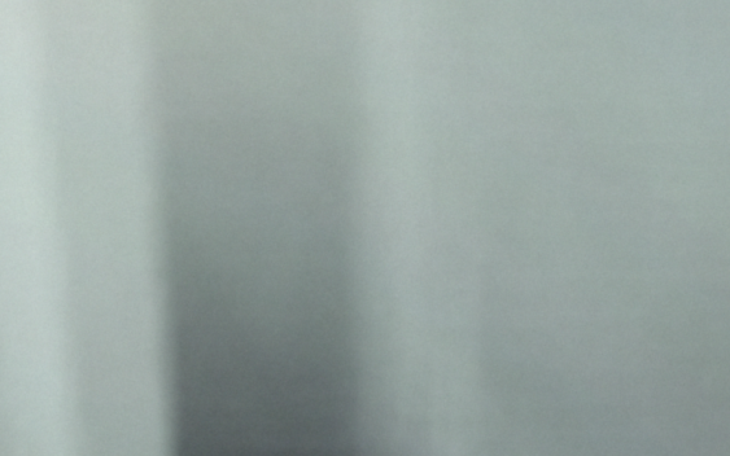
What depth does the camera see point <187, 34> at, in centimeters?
Roughly 10.9 centimeters.
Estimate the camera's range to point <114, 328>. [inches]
Maybe 4.8 inches.
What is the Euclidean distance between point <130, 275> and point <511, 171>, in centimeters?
Best guess: 3.8 centimeters.
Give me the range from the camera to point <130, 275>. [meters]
0.119 meters from the camera.
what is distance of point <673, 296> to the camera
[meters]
It's about 0.122 meters away.
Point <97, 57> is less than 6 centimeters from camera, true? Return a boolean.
False
